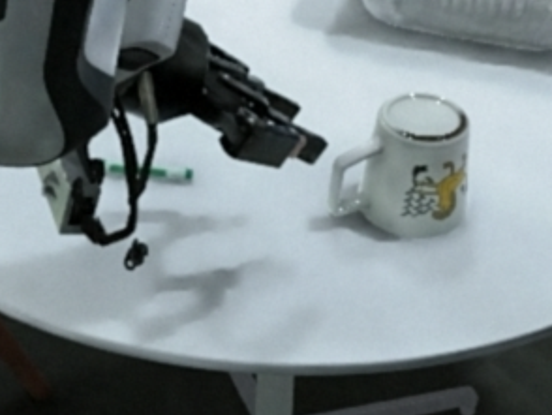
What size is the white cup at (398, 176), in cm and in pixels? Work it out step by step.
Real size ≈ 11.4 cm
Edges: (398, 94), (398, 234)
Size in the image = 234 − 94 = 140 px
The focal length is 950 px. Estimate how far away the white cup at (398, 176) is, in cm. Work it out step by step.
Depth = focal length × real size / size in the image = 950 × 11.4 / 140 = 77.4 cm
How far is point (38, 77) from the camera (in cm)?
40.3
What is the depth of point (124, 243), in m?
0.75
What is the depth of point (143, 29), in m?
0.54
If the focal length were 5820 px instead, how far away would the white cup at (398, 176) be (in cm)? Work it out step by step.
Depth = focal length × real size / size in the image = 5820 × 11.4 / 140 = 473.9 cm
